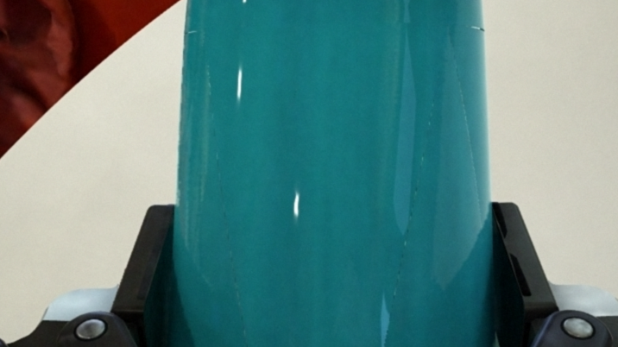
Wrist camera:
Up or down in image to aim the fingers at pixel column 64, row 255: down
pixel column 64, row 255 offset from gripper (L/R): left by 17.7 centimeters
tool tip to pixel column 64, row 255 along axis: 25.7 centimeters
